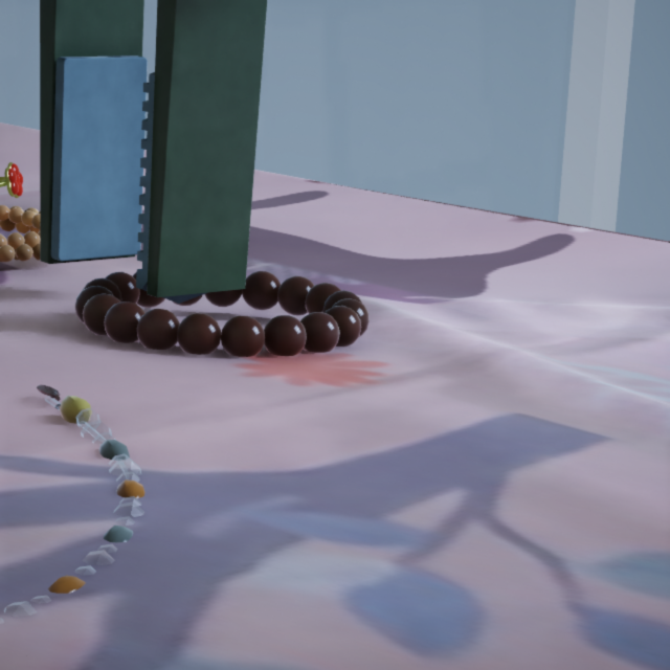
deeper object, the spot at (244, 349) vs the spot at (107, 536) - The spot at (244, 349)
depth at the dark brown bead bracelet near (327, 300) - 493 mm
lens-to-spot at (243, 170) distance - 485 mm
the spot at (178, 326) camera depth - 461 mm
